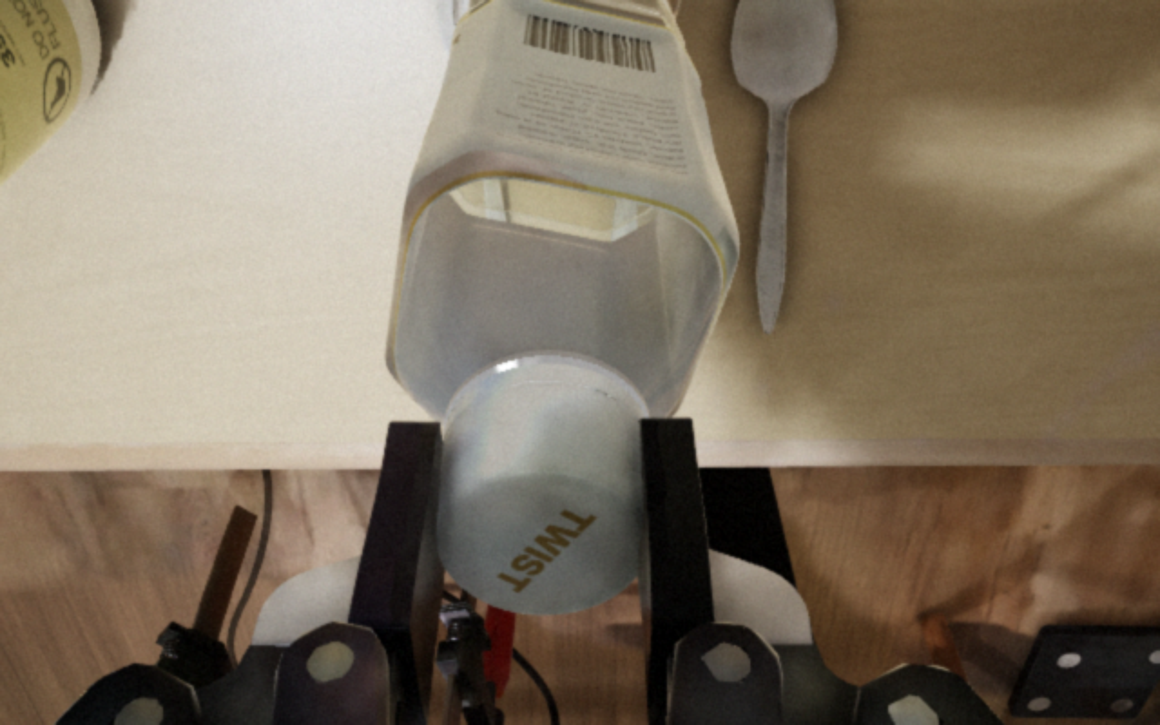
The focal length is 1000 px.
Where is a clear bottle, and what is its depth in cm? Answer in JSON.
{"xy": [615, 187], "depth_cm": 16.4}
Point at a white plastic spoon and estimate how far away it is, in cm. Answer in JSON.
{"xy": [782, 49], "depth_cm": 33.9}
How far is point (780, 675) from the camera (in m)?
0.11
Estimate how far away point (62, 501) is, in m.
1.53
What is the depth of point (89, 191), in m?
0.39
